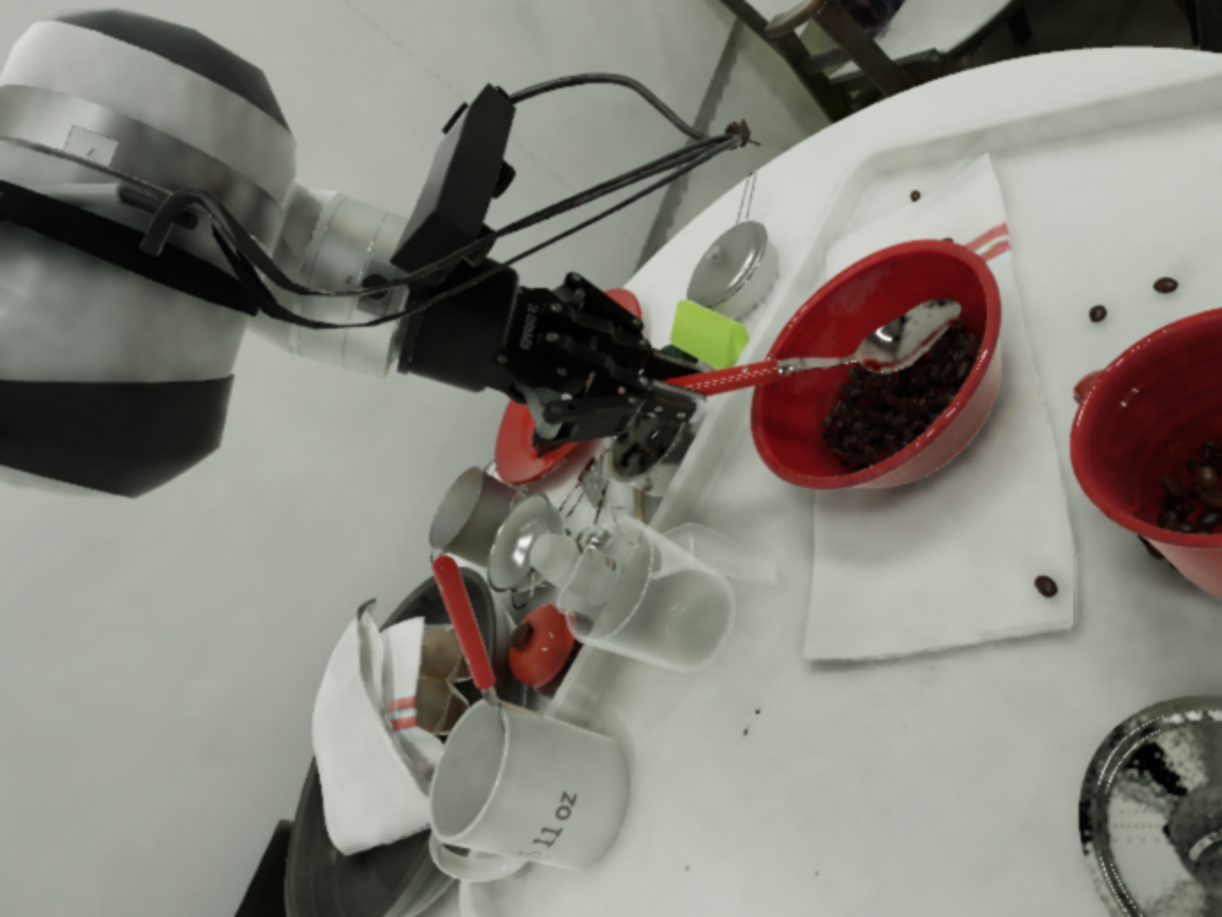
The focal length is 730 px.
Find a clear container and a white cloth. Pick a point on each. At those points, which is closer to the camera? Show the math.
Clear container: at (629, 606), depth ≈ 49.6 cm
White cloth: at (361, 780), depth ≈ 62.7 cm
Depths: 49.6 < 62.7
Closer: clear container
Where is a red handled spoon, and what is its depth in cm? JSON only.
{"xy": [903, 347], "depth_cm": 42.6}
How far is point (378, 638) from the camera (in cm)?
63.5
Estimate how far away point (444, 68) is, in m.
1.12
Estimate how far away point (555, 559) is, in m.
0.57
